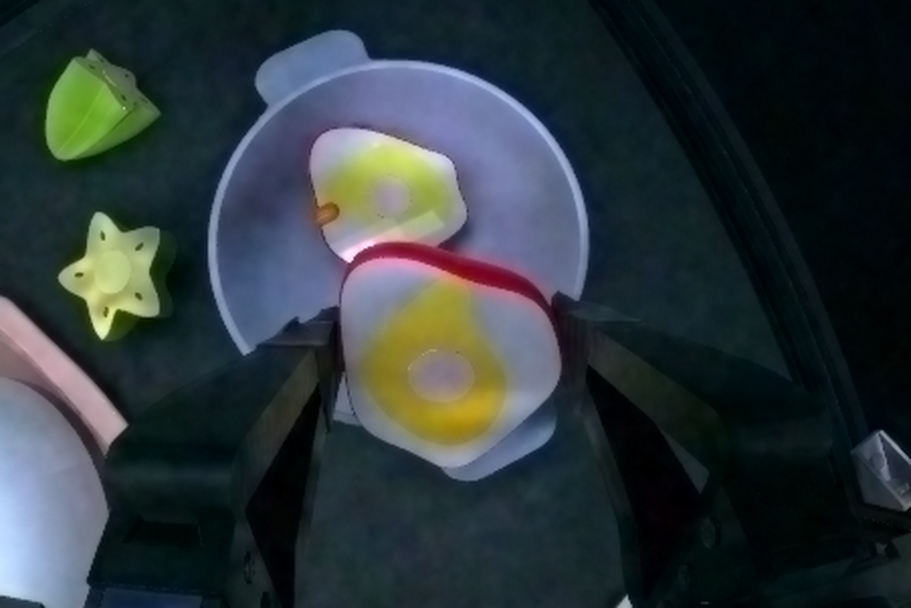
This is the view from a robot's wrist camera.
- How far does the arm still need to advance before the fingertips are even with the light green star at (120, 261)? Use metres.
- Approx. 0.059 m.
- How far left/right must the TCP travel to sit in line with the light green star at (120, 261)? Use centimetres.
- Around 11.6 cm to the left.
